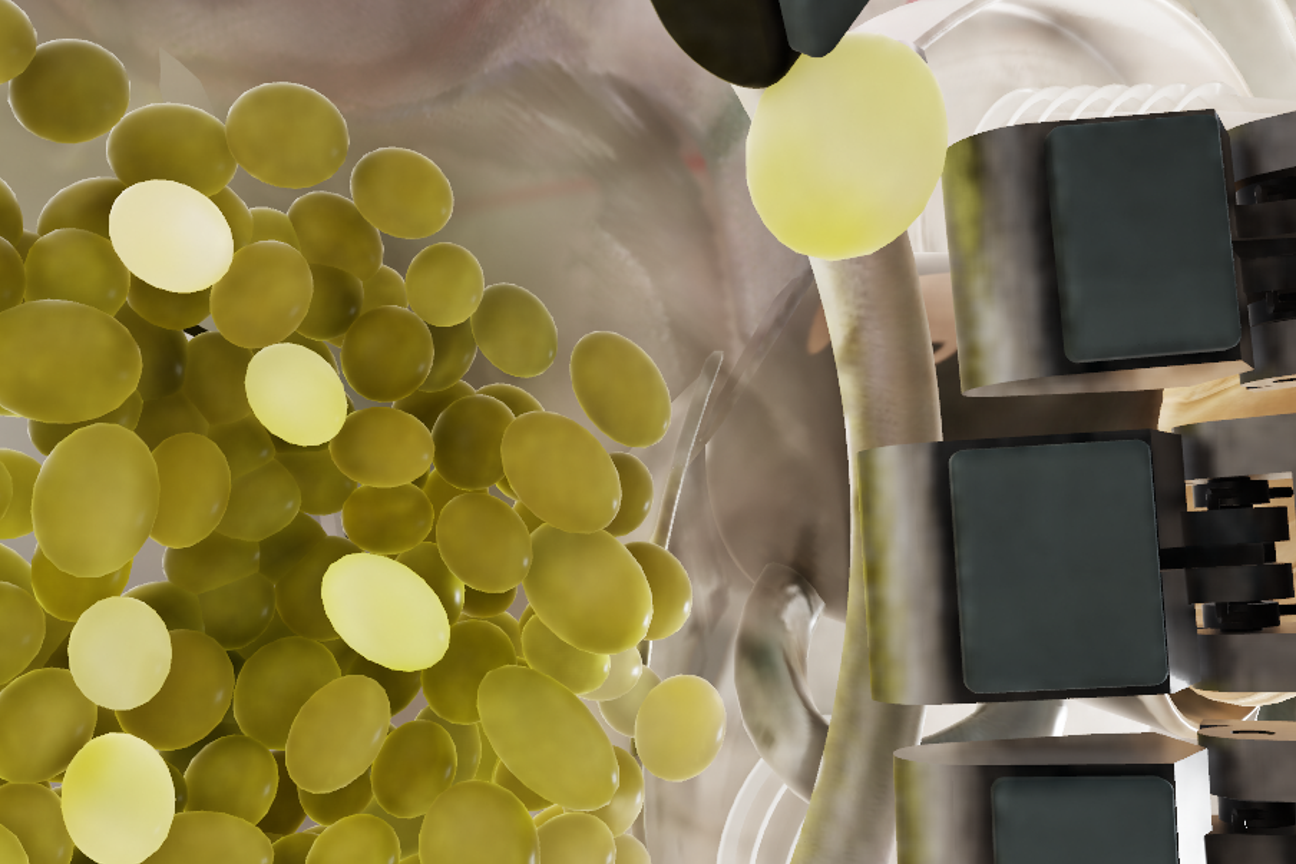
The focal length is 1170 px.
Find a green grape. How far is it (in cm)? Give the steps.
Location: (862, 136)
Edge pixels: (767, 227), (928, 66)
Size in pixels = √((928 - 767)² + (227 - 66)²) = 228 px
Actual size ≈ 2.2 cm
Depth = focal length · actual size / size in pixels = 1170 · 2.2 / 228 = 11.3 cm
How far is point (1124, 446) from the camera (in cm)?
10.5
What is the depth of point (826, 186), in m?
0.104
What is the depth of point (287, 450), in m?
0.206
